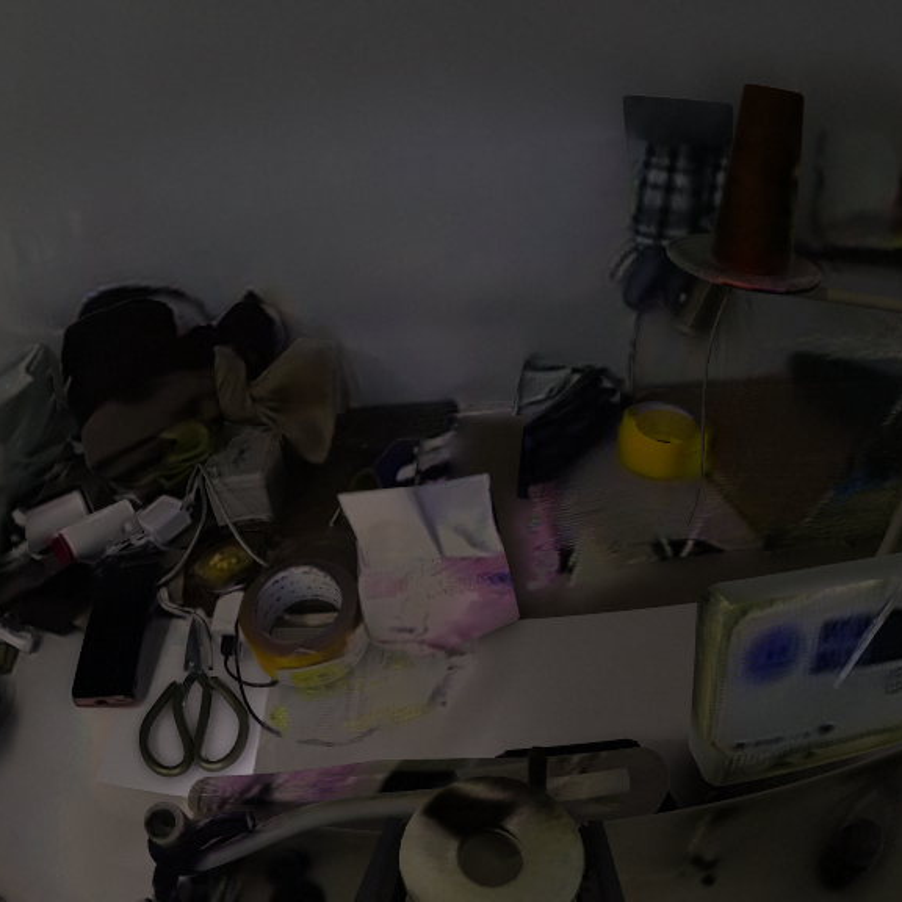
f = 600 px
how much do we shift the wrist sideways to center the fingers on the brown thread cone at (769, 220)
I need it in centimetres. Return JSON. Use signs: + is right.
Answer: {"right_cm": 16.6}
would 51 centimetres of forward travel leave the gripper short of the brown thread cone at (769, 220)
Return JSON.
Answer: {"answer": false}
